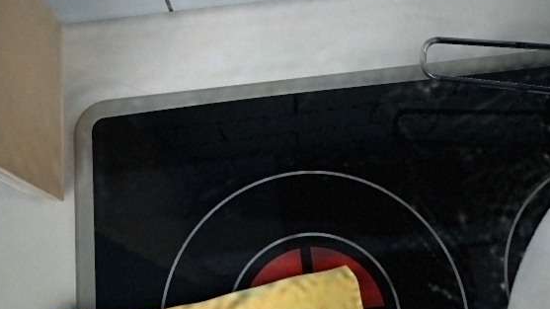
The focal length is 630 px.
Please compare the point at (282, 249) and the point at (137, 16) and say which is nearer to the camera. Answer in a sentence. I'd say the point at (282, 249).
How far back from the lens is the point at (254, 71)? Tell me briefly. Looks like 251 millimetres.
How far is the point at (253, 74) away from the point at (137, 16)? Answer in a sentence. I get 55 millimetres.
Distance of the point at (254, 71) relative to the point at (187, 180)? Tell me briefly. ~52 millimetres
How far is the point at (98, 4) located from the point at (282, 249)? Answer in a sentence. It comes to 121 millimetres.
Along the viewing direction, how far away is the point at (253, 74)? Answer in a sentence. The point at (253, 74) sits about 251 millimetres away.
